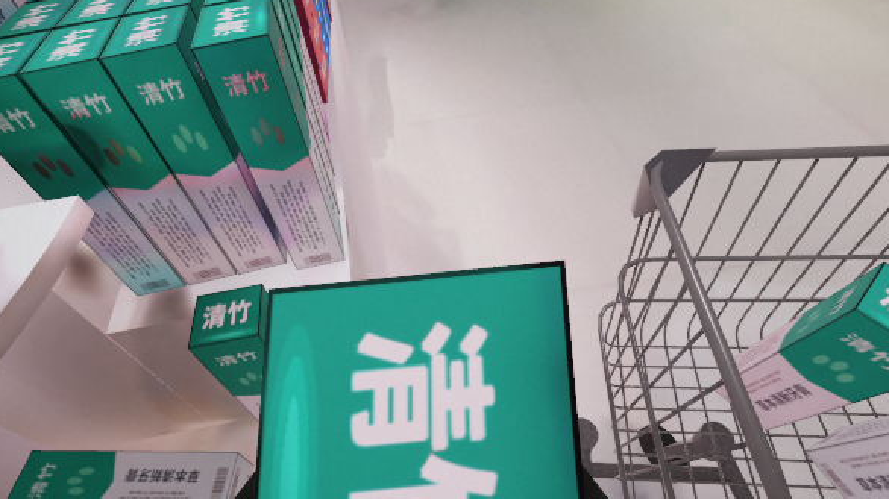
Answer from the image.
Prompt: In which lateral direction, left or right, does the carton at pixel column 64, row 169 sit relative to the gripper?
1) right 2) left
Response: 2

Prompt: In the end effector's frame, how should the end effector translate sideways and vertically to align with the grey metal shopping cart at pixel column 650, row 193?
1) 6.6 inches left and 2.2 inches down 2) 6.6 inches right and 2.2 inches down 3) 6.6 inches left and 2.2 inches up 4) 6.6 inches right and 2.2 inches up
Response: 2

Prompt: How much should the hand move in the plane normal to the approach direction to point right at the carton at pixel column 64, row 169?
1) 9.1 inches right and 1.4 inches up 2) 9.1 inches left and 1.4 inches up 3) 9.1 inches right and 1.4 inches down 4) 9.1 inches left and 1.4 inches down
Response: 4

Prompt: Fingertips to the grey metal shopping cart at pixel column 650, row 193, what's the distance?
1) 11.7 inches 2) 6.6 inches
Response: 1

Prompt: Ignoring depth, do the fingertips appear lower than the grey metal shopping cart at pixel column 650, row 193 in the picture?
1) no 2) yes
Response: 2

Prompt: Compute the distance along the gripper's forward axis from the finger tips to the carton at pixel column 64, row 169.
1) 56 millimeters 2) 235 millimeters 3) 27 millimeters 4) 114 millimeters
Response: 2

